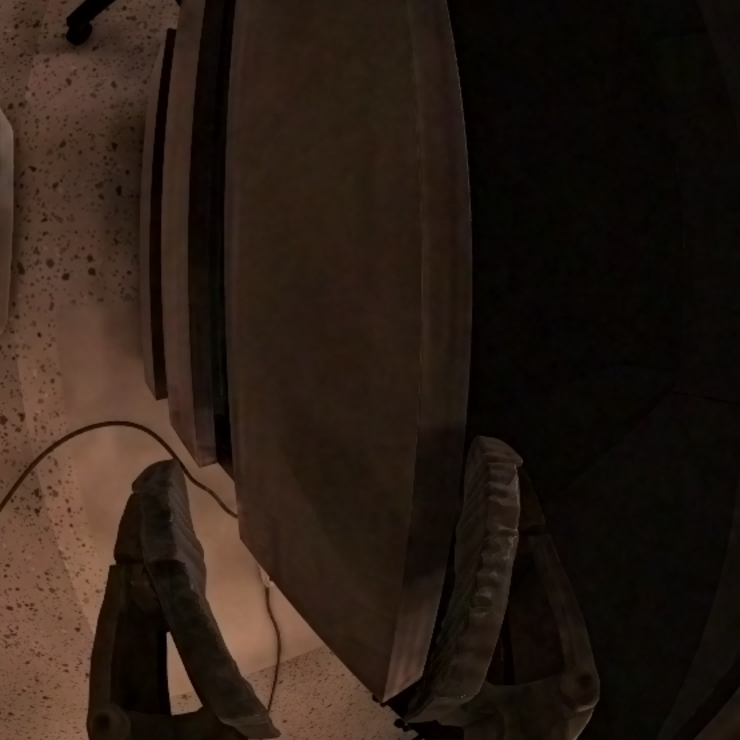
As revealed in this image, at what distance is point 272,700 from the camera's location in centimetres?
107.4

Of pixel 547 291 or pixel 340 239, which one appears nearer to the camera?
pixel 340 239

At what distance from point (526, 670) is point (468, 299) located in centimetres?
10.0

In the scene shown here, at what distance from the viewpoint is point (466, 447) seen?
248mm

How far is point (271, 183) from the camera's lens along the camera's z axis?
14.9cm

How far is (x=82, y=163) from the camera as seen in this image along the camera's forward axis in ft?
1.817

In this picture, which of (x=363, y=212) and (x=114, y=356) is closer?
(x=363, y=212)

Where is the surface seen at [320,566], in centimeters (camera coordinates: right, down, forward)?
(-1.8, 7.8, 14.8)

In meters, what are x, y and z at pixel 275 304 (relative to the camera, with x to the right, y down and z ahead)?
(-0.037, -0.026, 0.156)

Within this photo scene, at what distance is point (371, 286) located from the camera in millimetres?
107

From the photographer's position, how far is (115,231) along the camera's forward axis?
0.627 meters

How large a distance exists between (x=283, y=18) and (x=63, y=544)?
963 millimetres

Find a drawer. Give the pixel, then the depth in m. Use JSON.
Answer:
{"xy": [459, 282], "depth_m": 0.100}

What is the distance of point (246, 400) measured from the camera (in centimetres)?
19.4

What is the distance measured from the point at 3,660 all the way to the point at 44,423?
2.353 ft

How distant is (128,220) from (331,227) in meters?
0.726

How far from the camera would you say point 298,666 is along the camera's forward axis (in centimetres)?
110.8

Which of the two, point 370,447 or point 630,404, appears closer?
point 370,447
